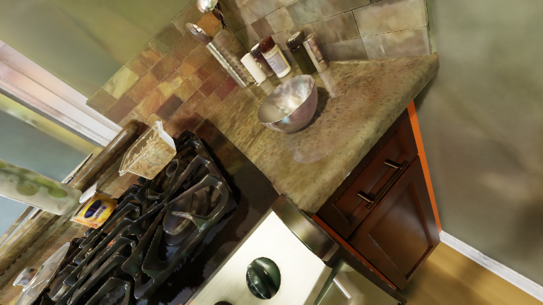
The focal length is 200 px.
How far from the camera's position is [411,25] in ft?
0.907

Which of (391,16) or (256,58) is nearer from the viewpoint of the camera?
(391,16)

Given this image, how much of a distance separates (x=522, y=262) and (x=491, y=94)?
652 mm

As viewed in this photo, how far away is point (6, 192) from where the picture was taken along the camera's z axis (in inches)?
12.84

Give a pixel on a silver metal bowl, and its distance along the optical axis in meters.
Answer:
(273, 113), 0.405 meters

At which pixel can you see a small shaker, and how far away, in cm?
(320, 64), 43.7 cm

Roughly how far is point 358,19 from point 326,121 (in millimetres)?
176

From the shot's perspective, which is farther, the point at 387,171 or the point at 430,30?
the point at 387,171

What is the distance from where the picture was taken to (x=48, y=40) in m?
0.533

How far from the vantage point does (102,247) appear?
593 mm

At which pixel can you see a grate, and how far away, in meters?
(75, 285), 0.404 meters

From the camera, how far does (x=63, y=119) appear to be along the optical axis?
174.6 cm

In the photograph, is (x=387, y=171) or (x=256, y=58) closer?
(x=387, y=171)

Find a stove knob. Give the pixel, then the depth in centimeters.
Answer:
(268, 284), 23.7 centimeters

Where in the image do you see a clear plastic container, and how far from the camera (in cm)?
[150,156], 48.4 cm

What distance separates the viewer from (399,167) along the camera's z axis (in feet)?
1.147

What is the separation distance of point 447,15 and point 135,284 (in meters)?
0.612

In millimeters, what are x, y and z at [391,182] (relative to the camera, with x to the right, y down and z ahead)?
(211, 53, 344)

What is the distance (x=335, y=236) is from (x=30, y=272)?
780 millimetres

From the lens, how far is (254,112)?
540 mm

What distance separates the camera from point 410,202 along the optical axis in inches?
19.97

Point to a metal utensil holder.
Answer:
[228, 43]

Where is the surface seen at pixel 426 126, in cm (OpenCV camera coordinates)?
(33.6, -5.6, 42.5)
